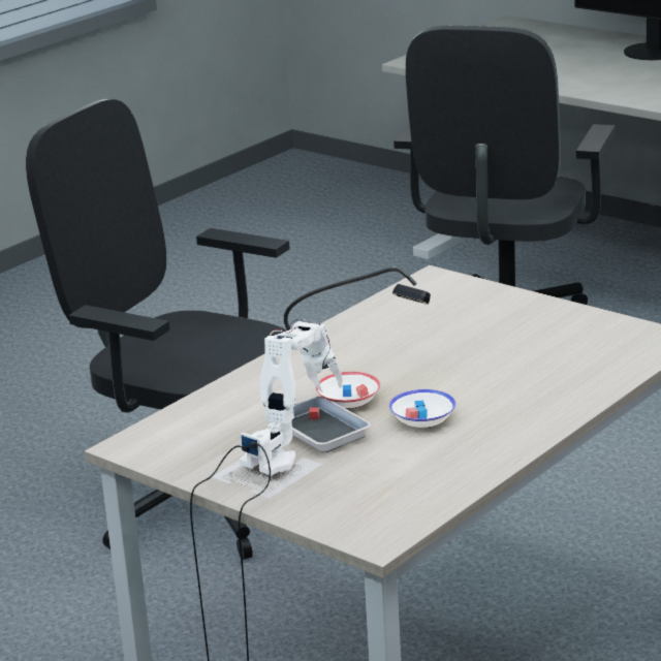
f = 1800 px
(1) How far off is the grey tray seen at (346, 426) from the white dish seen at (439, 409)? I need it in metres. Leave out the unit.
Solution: 0.20
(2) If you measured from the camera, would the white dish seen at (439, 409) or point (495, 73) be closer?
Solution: white dish seen at (439, 409)
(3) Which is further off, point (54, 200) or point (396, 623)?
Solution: point (54, 200)
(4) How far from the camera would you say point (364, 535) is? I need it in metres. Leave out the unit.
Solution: 3.40
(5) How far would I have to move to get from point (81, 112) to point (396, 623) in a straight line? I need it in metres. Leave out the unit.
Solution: 1.89
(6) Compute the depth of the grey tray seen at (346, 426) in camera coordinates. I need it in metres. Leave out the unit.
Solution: 3.80
